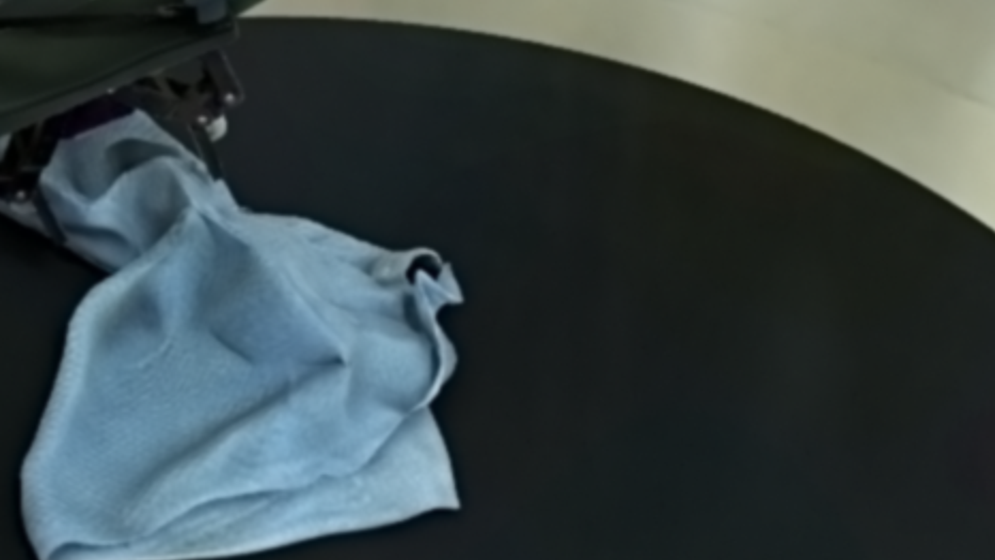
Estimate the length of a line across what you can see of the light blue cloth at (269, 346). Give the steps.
True span ≈ 21.1 cm
Opposite edges: (66, 342), (454, 350)
Span in the image = √((454 − 66)² + (350 − 342)²) = 388 px
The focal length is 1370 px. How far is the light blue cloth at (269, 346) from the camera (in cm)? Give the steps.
Depth = focal length × true span ÷ span in the image = 1370 × 21.1 ÷ 388 = 74.5 cm
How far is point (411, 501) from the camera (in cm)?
74.2
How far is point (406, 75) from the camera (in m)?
1.02
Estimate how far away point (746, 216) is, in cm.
99.4
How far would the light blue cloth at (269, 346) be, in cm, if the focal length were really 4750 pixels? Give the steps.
Depth = focal length × true span ÷ span in the image = 4750 × 21.1 ÷ 388 = 258.3 cm
